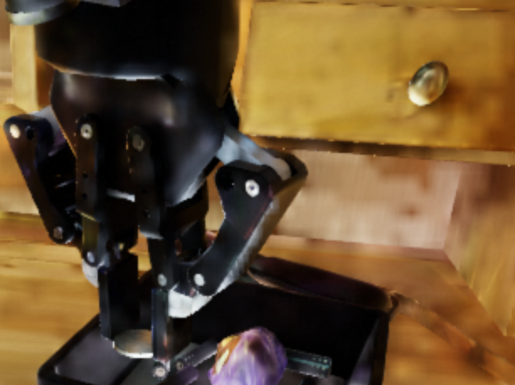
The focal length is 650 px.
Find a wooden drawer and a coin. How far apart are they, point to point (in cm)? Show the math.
Wooden drawer: pixel (392, 47), depth ≈ 37.8 cm
Coin: pixel (142, 343), depth ≈ 29.8 cm
Offset in the image plane ≈ 21.9 cm
Depth offset = 37.8 - 29.8 = 8.0 cm
Total distance = √(offset in the image plane² + depth offset²) = √(21.9² + 8.0²) = 23.3 cm
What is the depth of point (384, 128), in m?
0.396
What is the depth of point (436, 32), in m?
0.372
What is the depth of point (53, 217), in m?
0.287
